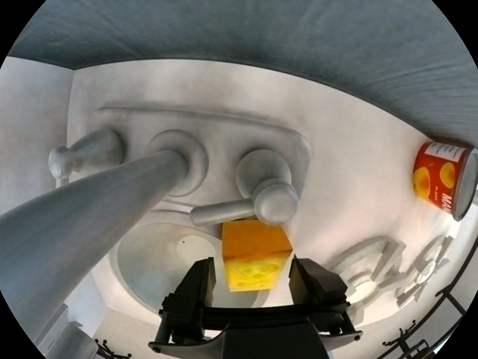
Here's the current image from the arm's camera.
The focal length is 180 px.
### to get to the spot at (136, 92), which way does the gripper go and how far on each axis
A) right: 8.0 centimetres; up: 11.9 centimetres; forward: 2.1 centimetres
B) left: 8.0 centimetres; down: 11.9 centimetres; forward: 2.1 centimetres
C) left: 8.0 centimetres; up: 11.9 centimetres; forward: 2.1 centimetres
D) right: 8.0 centimetres; down: 11.9 centimetres; forward: 2.1 centimetres
C

### to get to the spot at (277, 141), which way does the gripper go and how far on each axis
A) right: 1.2 centimetres; down: 8.2 centimetres; forward: 0.6 centimetres
B) right: 1.2 centimetres; up: 8.2 centimetres; forward: 0.6 centimetres
B

### to get to the spot at (194, 122), which way does the gripper go and how far on each axis
A) right: 3.4 centimetres; up: 9.3 centimetres; forward: 0.7 centimetres
B) right: 3.4 centimetres; down: 9.3 centimetres; forward: 0.7 centimetres
C) left: 3.4 centimetres; up: 9.3 centimetres; forward: 0.7 centimetres
D) left: 3.4 centimetres; down: 9.3 centimetres; forward: 0.7 centimetres
C

